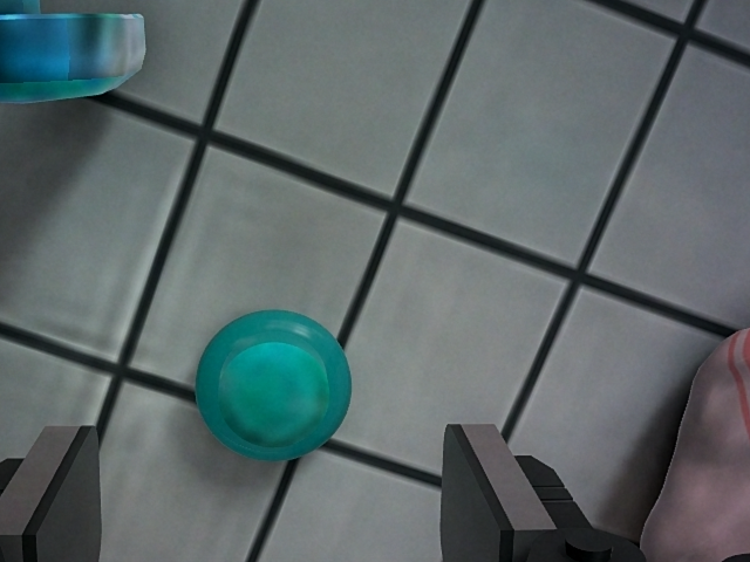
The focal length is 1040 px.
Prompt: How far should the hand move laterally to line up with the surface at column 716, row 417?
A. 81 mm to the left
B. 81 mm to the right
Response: B. 81 mm to the right

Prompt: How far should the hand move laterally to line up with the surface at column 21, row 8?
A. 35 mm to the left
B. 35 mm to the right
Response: A. 35 mm to the left

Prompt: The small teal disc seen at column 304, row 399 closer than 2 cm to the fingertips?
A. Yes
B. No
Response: B. No

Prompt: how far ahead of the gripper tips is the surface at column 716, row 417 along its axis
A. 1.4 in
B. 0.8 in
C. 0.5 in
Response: A. 1.4 in

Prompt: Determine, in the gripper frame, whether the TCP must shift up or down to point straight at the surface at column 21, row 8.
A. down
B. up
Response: B. up

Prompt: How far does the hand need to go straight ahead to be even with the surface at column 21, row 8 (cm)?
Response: 1.3 cm

